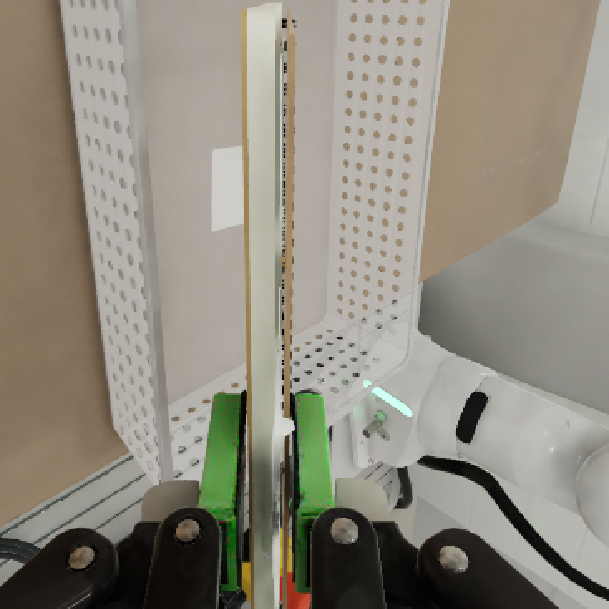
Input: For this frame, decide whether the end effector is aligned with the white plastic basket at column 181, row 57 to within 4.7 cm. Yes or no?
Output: no
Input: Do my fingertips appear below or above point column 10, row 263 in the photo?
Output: below
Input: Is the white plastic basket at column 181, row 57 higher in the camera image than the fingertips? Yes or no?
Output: yes
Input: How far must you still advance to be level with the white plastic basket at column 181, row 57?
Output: 200 mm
